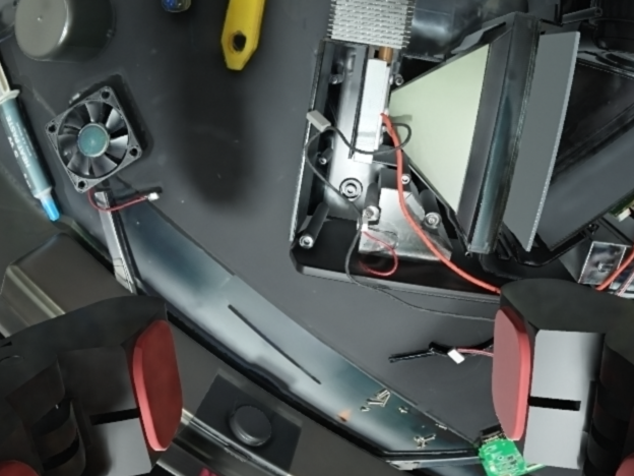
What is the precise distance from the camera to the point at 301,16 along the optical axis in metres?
0.21

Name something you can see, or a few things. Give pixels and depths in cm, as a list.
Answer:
- dark grey round cap (49, 4): 18.8 cm
- thermal paste syringe (15, 119): 25.7 cm
- finned metal block (368, 17): 15.8 cm

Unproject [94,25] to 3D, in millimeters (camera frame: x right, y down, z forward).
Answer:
(-132, -118, 213)

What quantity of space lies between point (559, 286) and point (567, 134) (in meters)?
0.12

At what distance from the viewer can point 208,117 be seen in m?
0.24

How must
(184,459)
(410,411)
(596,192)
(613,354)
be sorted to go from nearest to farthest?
(613,354) < (596,192) < (184,459) < (410,411)

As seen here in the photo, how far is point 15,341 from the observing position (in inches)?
3.64

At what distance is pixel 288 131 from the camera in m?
0.24

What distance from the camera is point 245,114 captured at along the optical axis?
23.9 cm

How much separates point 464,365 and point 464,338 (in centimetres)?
2.3

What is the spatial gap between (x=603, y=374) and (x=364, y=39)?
145 mm

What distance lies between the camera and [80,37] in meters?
0.21

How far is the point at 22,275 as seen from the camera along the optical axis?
0.24 metres

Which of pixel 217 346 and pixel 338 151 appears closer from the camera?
pixel 338 151

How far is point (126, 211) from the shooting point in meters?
0.28

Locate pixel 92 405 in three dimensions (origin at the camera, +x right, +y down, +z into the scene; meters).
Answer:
(-0.054, 0.042, 0.094)

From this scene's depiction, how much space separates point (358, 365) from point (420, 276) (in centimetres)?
12.7

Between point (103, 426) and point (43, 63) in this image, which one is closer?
point (103, 426)
